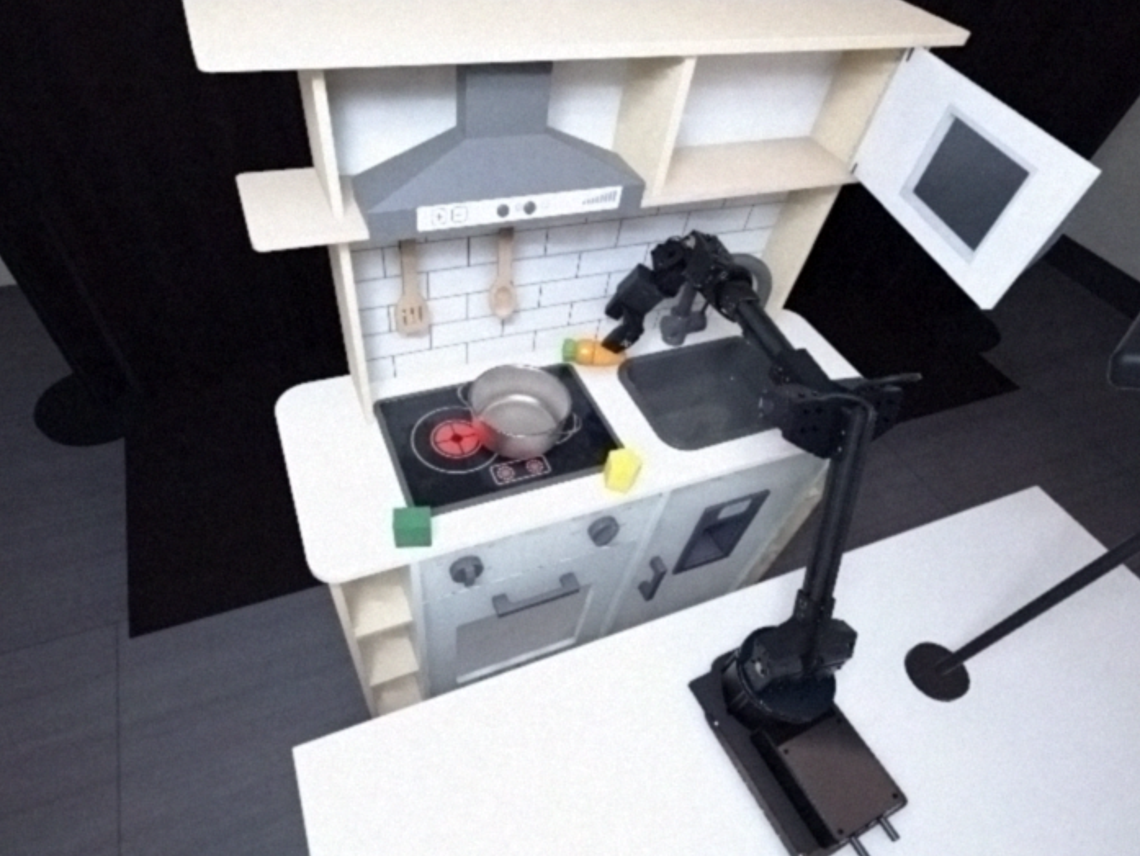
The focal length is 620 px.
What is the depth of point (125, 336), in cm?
133.8
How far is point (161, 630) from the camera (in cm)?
114.1
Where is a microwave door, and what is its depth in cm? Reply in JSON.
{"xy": [973, 210], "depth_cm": 56.0}
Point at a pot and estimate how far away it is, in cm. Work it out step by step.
Position in the image: (504, 424)
Edge pixels: (474, 432), (565, 386)
Size in the image = sqrt((565 - 474)**2 + (432 - 386)**2) = 102 px
Actual size ~ 12.4 cm
Distance from the camera = focal length * actual size / size in the image = 620 * 12.4 / 102 = 75.4 cm
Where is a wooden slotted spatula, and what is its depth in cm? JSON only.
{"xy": [417, 300], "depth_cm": 70.9}
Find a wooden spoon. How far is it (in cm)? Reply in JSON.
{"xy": [498, 303], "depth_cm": 75.7}
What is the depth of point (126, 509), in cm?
128.5
